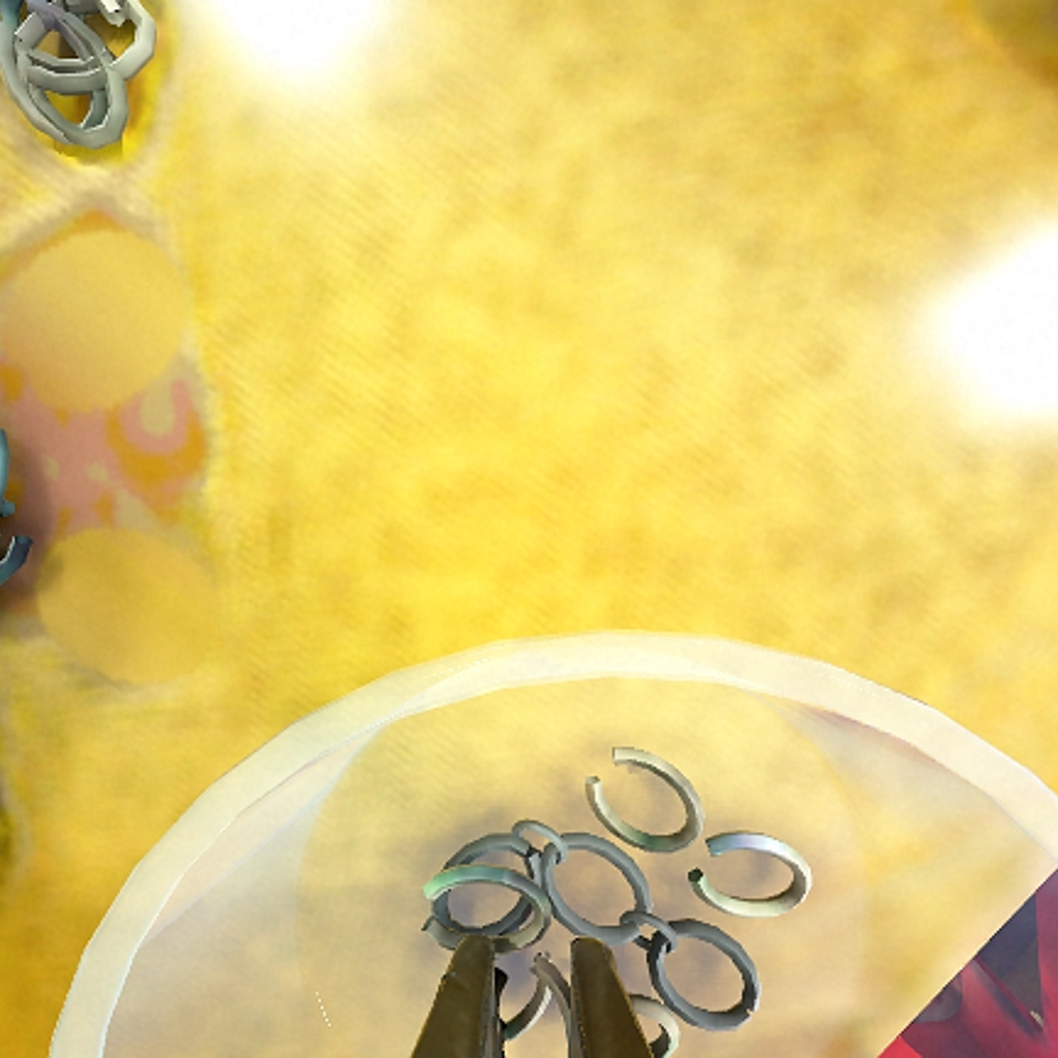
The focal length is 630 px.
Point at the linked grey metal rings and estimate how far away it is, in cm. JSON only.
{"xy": [615, 855], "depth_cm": 9.6}
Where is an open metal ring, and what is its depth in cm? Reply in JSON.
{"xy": [735, 836], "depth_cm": 9.3}
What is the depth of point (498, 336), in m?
0.094
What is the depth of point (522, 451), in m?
0.096
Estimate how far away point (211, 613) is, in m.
0.100
